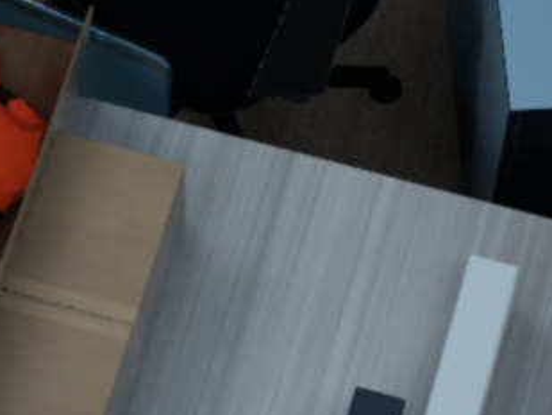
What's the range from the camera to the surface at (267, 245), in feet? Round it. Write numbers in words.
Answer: fifteen feet
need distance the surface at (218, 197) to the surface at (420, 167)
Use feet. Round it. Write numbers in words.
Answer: three feet
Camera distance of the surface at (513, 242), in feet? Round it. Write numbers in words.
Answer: sixteen feet
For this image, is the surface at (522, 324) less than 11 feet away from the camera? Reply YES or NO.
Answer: NO
